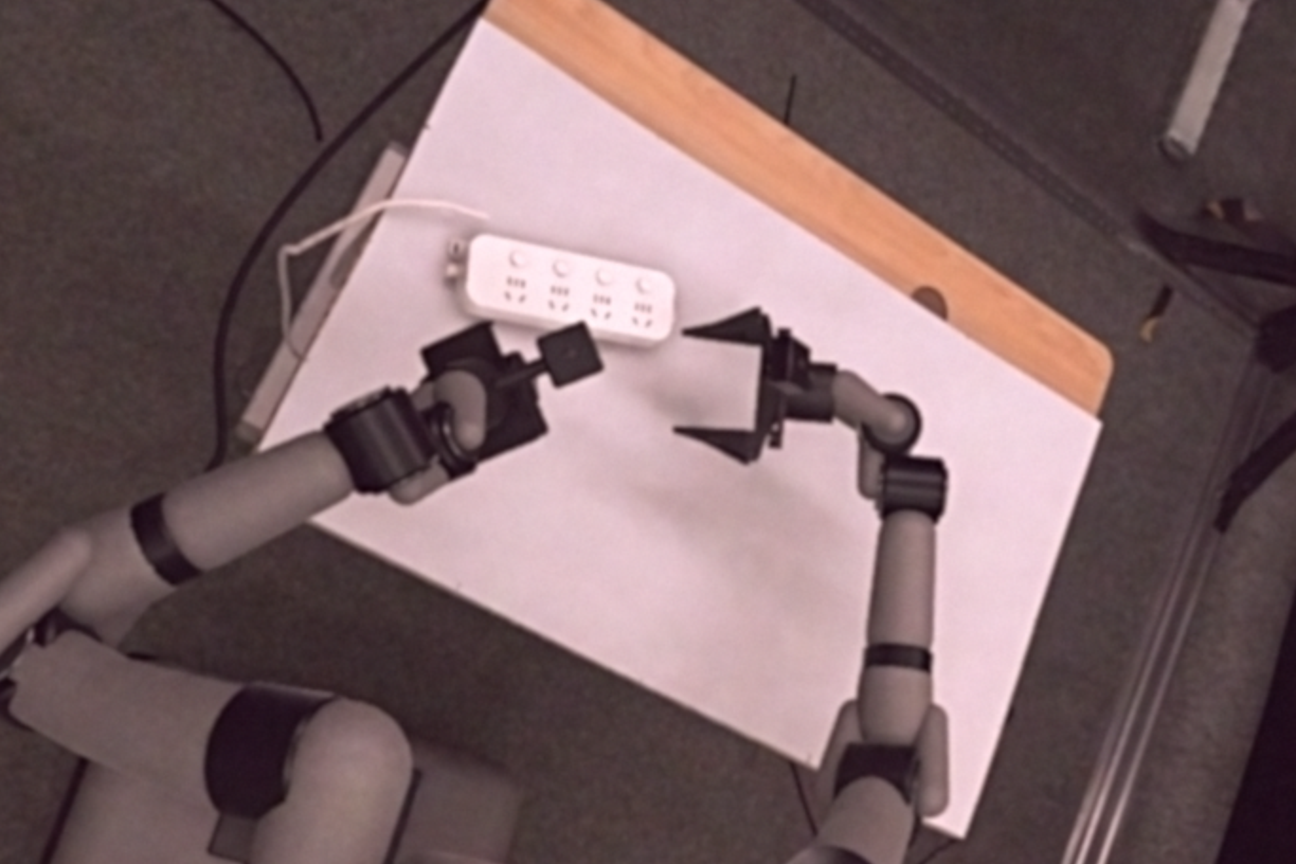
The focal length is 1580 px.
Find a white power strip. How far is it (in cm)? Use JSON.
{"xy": [533, 290], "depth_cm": 145.5}
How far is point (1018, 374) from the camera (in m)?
1.759
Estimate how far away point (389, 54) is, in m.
2.118
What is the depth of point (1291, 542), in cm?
284.9
